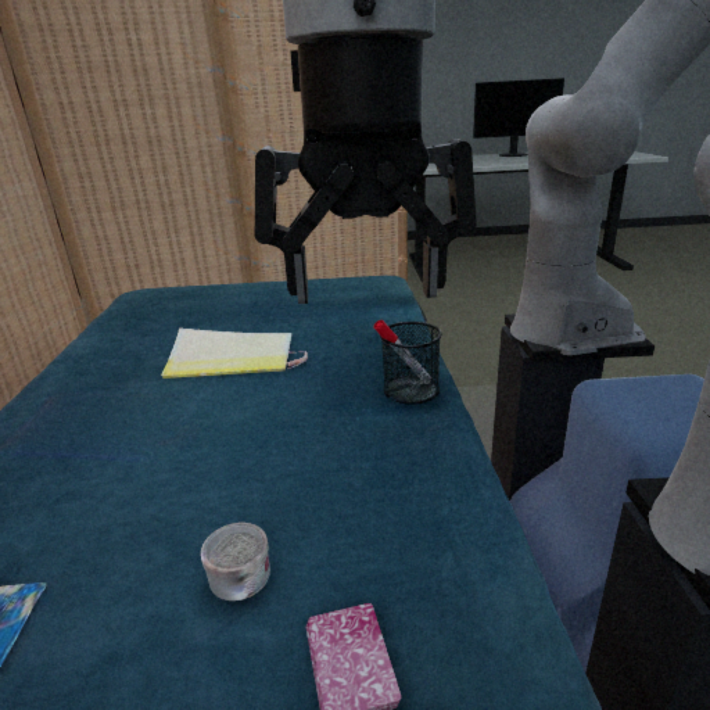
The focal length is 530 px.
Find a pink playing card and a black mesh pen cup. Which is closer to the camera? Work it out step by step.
Pink playing card: pixel (358, 663), depth: about 41.7 cm
Black mesh pen cup: pixel (427, 393), depth: about 80.1 cm
Compare the depths: 41.7 < 80.1
Closer: pink playing card
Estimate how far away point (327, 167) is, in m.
0.335
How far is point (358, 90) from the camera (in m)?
0.294
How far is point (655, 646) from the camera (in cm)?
52.8
